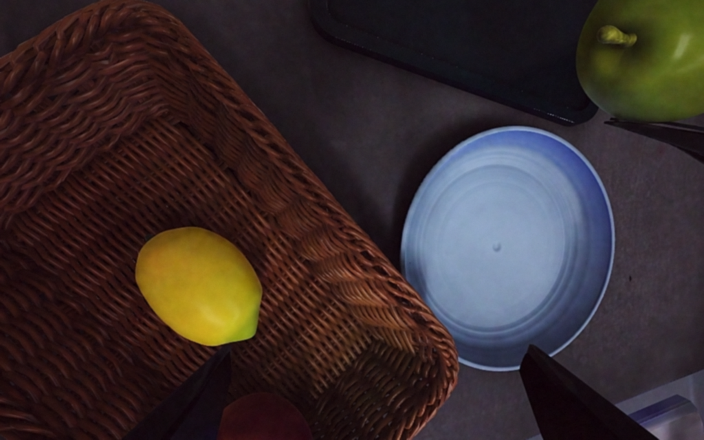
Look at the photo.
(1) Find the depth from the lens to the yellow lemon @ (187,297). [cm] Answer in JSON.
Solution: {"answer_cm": 15.2}
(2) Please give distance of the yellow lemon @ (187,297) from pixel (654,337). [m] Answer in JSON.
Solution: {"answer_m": 0.442}
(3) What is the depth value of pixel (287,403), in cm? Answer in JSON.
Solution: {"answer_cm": 18.9}
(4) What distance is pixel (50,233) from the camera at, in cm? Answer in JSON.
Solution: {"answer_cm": 18.6}
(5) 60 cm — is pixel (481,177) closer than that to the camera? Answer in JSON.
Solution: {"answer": true}
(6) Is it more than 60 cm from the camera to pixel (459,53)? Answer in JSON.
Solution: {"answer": false}
